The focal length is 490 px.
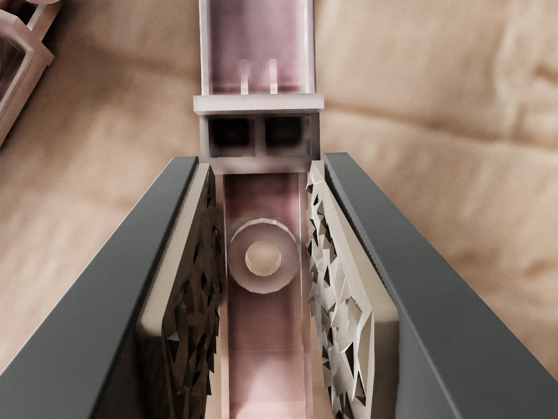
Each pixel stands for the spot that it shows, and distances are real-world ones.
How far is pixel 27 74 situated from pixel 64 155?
0.018 metres

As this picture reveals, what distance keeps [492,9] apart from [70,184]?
0.327ft

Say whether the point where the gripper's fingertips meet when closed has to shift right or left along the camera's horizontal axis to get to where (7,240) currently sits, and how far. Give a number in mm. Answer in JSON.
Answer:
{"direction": "left", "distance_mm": 54}

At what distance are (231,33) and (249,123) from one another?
0.018m

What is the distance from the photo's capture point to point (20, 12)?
10.2cm

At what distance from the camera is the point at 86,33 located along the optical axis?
10.9 centimetres

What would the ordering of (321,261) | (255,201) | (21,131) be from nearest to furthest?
(321,261)
(255,201)
(21,131)

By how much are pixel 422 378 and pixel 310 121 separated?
5.6 centimetres

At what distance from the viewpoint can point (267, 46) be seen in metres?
0.089

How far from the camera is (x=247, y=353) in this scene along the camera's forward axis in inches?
3.42

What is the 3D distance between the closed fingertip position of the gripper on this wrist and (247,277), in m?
0.009

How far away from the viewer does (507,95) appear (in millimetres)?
104

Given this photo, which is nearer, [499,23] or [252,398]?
[252,398]

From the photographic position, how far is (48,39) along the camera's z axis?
109 millimetres

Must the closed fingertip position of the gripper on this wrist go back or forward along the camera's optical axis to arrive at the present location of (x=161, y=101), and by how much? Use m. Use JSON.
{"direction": "forward", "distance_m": 0.023}

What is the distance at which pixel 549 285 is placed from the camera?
9.6cm

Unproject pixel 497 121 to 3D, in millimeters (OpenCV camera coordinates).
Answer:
(46, -19, 103)

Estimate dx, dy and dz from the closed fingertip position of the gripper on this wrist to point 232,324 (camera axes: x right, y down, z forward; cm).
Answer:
(-0.6, 1.7, 0.4)

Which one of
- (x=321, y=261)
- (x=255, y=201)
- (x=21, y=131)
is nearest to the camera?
(x=321, y=261)

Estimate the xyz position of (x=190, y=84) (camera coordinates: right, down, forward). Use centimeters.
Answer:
(-1.9, -2.7, 10.7)

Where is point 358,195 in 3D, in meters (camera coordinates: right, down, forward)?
(0.010, -0.002, 0.060)

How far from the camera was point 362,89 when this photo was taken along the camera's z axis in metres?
0.106

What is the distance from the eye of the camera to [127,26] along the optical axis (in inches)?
4.30

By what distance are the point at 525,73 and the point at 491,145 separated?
0.018 m

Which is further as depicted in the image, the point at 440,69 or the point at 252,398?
the point at 440,69

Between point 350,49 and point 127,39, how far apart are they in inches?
1.96

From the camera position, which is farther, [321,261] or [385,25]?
[385,25]
